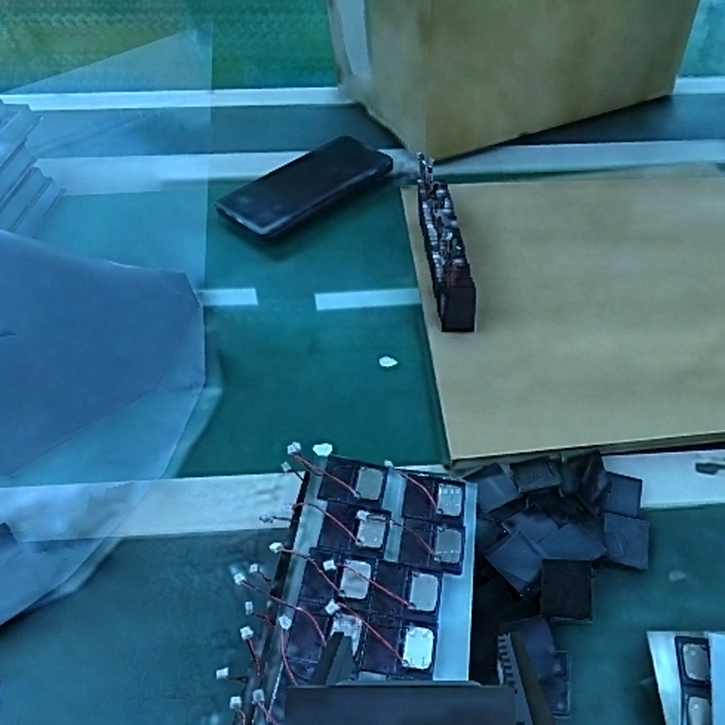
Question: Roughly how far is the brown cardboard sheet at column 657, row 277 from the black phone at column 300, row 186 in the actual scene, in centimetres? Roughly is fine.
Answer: Roughly 33 centimetres in a straight line.

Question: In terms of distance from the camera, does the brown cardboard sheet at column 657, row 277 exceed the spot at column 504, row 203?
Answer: No.

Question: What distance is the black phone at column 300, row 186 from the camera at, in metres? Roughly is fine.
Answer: I'd estimate 0.56 metres.

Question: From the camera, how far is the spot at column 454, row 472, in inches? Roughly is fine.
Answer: That's 13 inches.

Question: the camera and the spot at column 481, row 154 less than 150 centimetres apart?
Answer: Yes.

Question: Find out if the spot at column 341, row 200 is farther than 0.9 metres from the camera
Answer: No.

